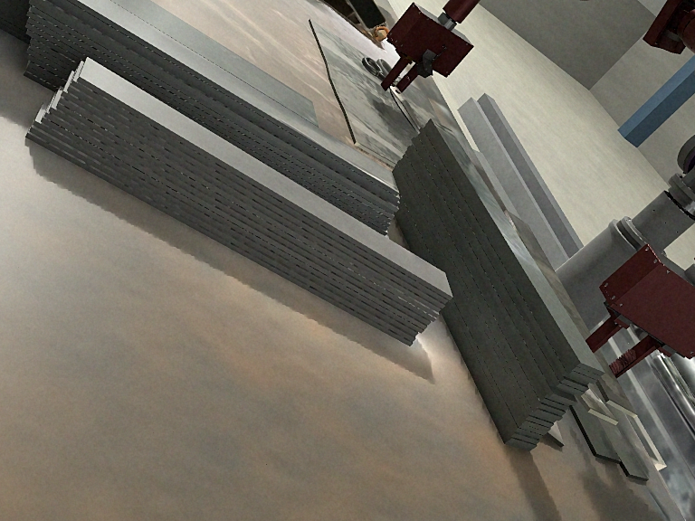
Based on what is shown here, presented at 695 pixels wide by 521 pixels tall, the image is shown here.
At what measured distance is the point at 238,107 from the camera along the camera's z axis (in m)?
0.911

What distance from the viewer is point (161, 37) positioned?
0.882m

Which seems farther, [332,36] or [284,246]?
[332,36]

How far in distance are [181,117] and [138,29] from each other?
0.359ft

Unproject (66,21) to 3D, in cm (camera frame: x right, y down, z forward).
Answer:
(-28.7, -24.5, 81.9)

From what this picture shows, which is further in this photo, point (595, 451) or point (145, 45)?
point (595, 451)

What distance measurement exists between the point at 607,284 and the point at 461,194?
8.87 inches

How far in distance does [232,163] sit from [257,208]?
5.5 cm

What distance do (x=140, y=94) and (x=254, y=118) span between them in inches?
5.82

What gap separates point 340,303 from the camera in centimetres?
91.8

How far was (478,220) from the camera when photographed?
1.089m

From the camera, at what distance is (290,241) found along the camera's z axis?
2.891 ft

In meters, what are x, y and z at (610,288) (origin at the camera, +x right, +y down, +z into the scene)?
(0.336, 0.035, 1.061)

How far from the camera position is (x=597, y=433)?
3.683 feet

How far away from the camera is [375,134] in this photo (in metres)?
1.434

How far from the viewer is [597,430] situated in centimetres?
113.0

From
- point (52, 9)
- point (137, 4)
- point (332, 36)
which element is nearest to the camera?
point (52, 9)
